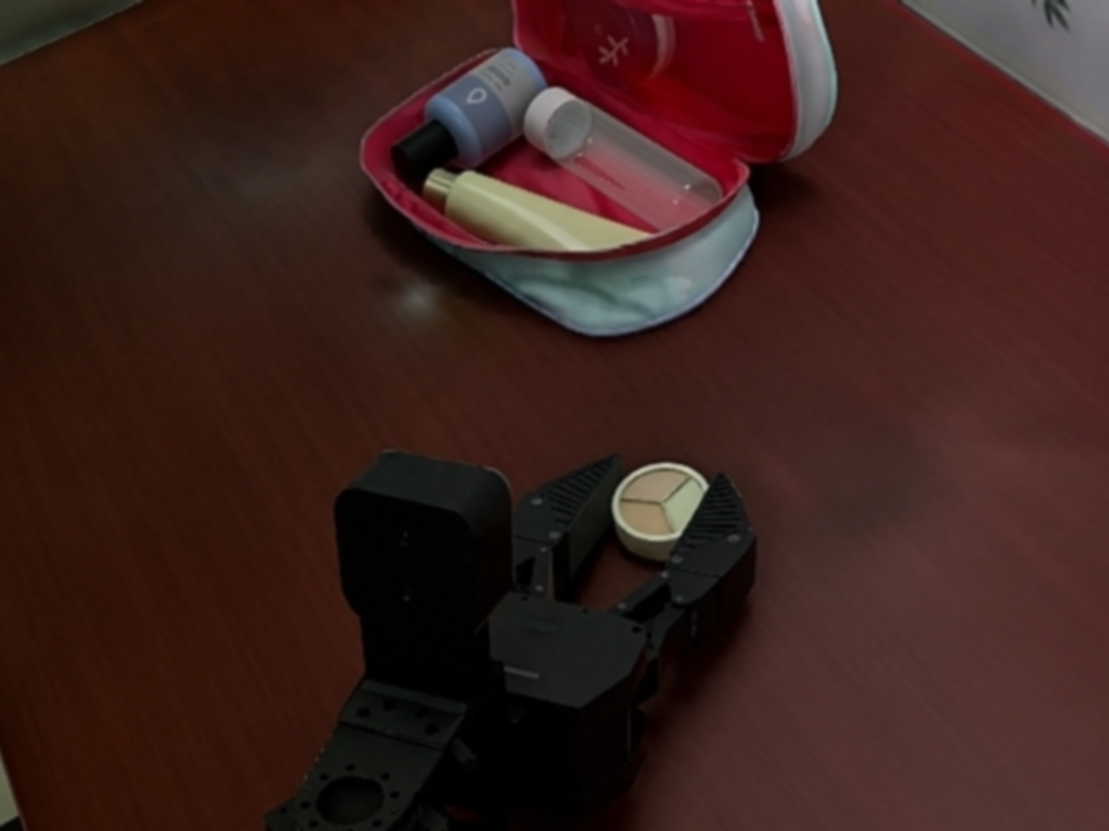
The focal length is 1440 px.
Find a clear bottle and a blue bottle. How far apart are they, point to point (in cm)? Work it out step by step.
Clear bottle: pixel (643, 167), depth: about 75.2 cm
Blue bottle: pixel (507, 82), depth: about 81.2 cm
Gap in the image plane: about 9.5 cm
Depth gap = 81.2 - 75.2 = 6.0 cm
Total distance = sqrt(gap in the image plane^2 + depth gap^2) = sqrt(9.5^2 + 6.0^2) = 11.2 cm
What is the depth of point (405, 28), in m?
0.946
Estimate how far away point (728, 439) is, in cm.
68.1
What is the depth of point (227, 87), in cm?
94.3
